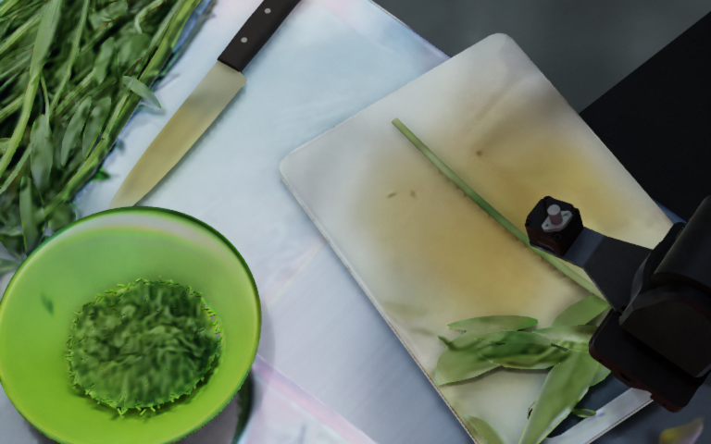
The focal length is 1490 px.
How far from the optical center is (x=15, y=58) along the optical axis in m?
1.14

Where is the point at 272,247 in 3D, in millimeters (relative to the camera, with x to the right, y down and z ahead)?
(-61, 19, 1088)

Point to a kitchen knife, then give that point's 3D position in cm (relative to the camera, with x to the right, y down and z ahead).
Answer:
[252, 41], at (-8.0, -14.0, 115.4)

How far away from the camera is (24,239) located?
109.5 centimetres

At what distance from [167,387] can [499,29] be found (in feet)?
4.19

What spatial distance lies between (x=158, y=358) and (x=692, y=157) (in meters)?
0.95

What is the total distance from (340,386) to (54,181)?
27.3 centimetres

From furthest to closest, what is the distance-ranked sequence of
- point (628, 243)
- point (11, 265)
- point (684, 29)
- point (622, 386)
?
point (684, 29), point (11, 265), point (622, 386), point (628, 243)

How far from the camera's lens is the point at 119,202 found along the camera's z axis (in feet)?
3.62

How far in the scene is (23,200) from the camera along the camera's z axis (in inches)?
42.97

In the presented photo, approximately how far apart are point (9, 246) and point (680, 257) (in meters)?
0.52

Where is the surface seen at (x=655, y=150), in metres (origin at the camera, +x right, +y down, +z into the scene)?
(0.361, -0.086, 1.788)

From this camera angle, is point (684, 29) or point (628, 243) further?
point (684, 29)

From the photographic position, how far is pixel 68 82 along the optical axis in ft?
3.74

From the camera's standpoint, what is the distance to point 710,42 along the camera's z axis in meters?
1.85

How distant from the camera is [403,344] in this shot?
3.425ft

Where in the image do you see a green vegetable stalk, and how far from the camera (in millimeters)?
[476,198], 1080 millimeters

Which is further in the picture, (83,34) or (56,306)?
(83,34)

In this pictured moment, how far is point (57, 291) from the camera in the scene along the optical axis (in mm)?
1049
